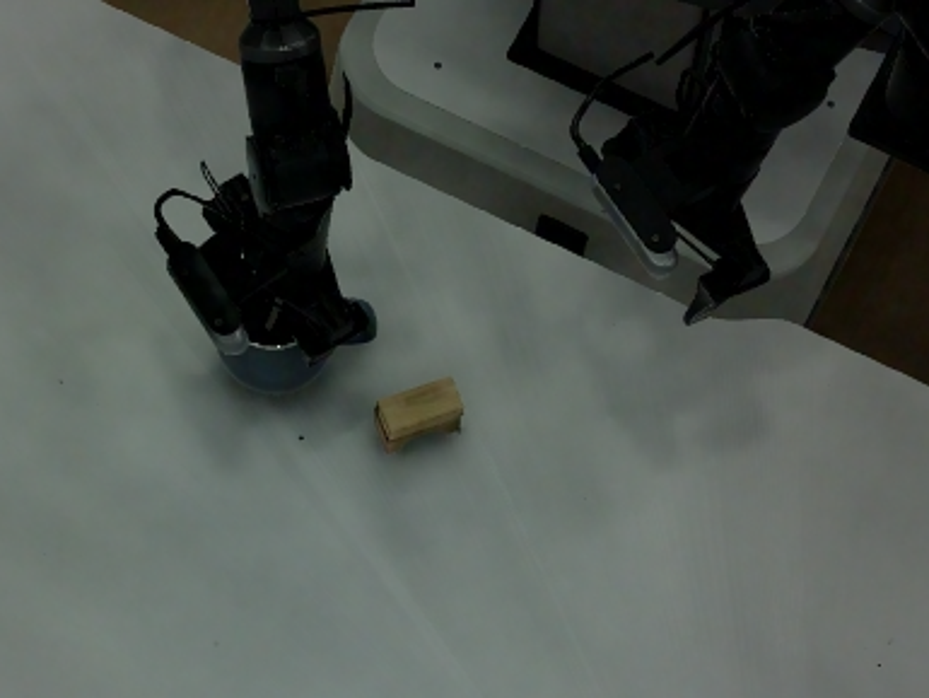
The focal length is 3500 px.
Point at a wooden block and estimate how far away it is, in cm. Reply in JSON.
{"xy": [416, 416], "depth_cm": 265.4}
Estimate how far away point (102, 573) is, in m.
2.654
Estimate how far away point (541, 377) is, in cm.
271.6
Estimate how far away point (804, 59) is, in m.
2.314
